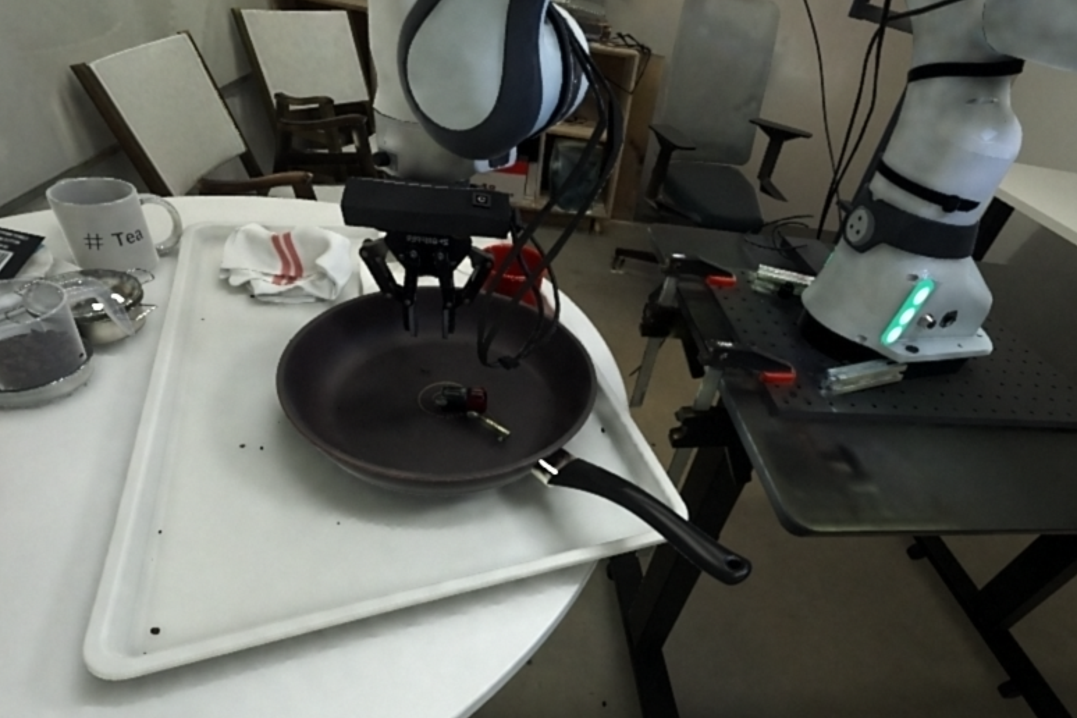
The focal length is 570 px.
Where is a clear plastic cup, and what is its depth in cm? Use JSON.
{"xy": [17, 336], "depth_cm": 49.2}
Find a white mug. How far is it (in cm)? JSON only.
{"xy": [86, 209], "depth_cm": 63.7}
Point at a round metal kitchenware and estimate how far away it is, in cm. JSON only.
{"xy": [28, 395], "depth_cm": 52.1}
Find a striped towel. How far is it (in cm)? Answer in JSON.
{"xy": [316, 269], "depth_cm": 71.6}
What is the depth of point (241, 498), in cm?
48.8
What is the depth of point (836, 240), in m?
1.19
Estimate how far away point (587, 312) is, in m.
2.27
